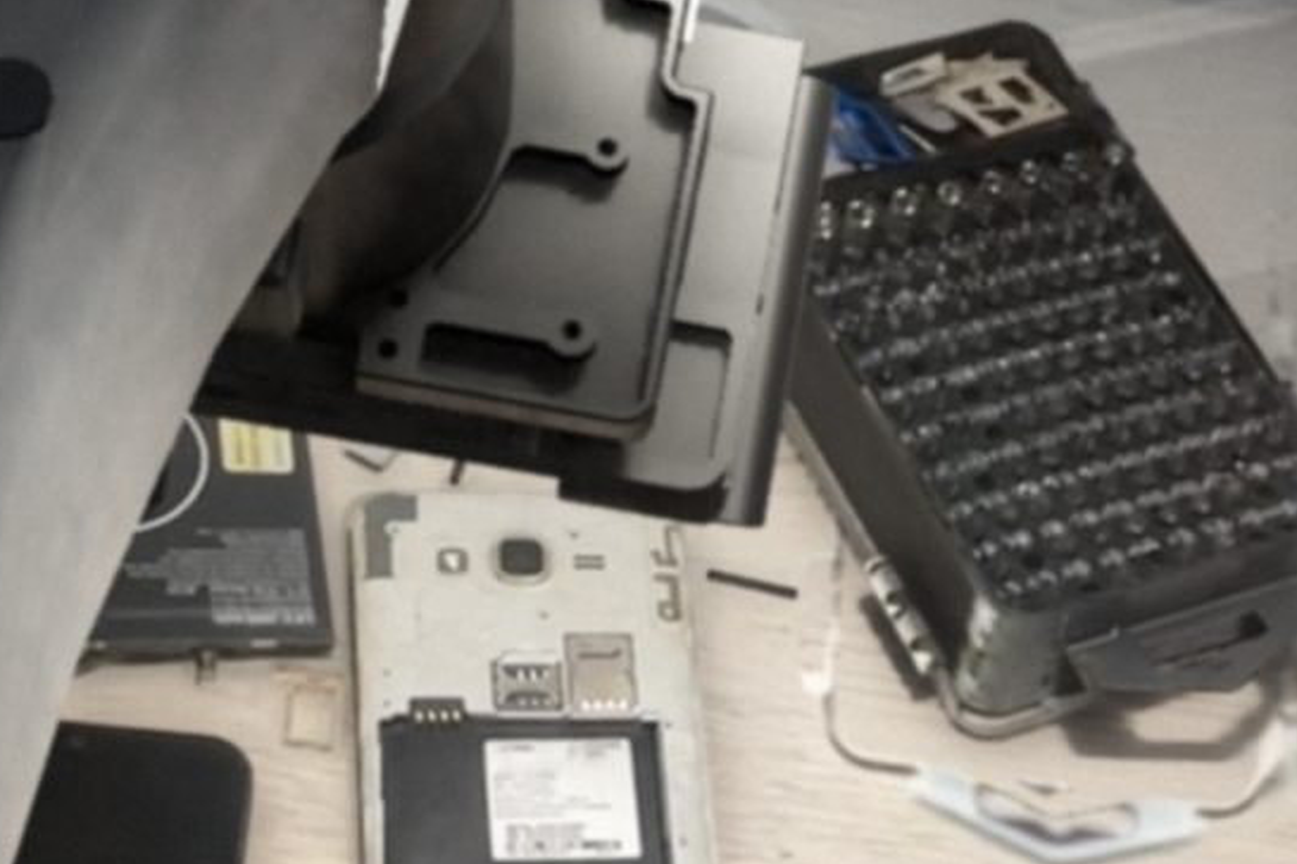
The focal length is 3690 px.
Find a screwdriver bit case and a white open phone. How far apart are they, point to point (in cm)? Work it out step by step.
Screwdriver bit case: at (1210, 303), depth ≈ 82.4 cm
White open phone: at (519, 831), depth ≈ 76.5 cm
Offset in the image plane ≈ 18.5 cm
Depth offset = 82.4 - 76.5 = 5.9 cm
Total distance = sqrt(offset in the image plane^2 + depth offset^2) = sqrt(18.5^2 + 5.9^2) = 19.4 cm
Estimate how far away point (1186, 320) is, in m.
0.834
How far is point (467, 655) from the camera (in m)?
0.787
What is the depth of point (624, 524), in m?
0.816
